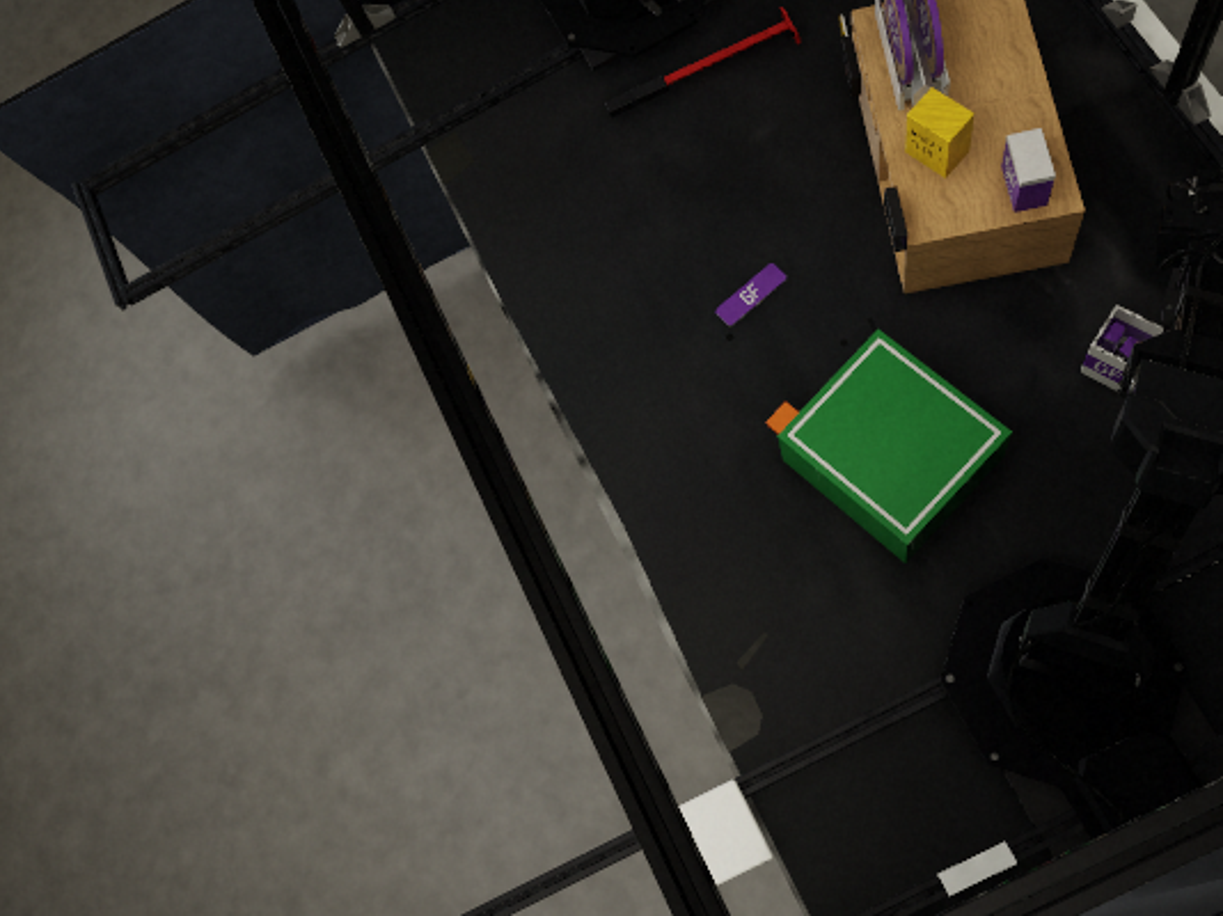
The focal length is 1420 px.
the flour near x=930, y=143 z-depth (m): 1.39
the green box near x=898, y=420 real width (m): 0.17
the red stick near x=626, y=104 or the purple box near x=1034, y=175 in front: purple box
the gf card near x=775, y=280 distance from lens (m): 1.57
